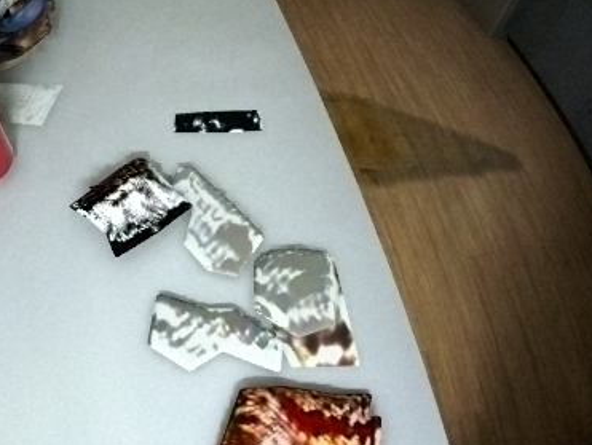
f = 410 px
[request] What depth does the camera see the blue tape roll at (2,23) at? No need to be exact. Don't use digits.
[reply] forty-six centimetres
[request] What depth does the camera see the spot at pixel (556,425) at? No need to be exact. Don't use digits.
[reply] one hundred fourteen centimetres
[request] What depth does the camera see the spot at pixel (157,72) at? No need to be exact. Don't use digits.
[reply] fifty-three centimetres
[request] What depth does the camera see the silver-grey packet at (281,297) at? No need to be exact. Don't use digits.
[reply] forty centimetres
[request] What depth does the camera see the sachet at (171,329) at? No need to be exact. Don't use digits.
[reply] thirty-six centimetres
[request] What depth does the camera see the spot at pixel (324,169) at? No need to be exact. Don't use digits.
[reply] fifty centimetres
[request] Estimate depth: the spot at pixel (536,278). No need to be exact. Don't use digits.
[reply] one hundred forty-three centimetres
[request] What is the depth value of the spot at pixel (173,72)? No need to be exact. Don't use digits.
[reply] fifty-four centimetres
